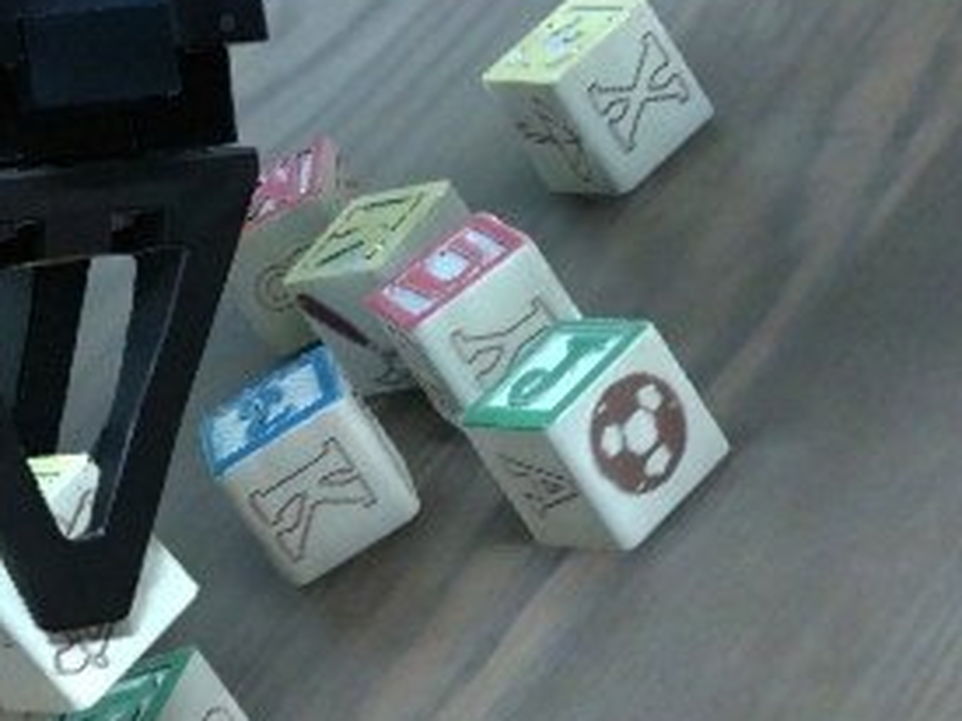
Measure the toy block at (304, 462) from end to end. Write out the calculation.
True span ~ 4.0 cm
Edge pixels: (255, 388), (363, 550)
Apparent span = sqrt((363 - 255)**2 + (550 - 388)**2) = 195 px
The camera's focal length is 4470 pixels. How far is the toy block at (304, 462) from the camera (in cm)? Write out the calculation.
Depth = focal length * true span / apparent span = 4470 * 4.0 / 195 = 91.7 cm
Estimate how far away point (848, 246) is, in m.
0.865
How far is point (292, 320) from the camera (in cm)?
96.6
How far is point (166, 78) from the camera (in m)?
0.692
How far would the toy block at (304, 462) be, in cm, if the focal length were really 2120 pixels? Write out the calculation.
Depth = focal length * true span / apparent span = 2120 * 4.0 / 195 = 43.5 cm
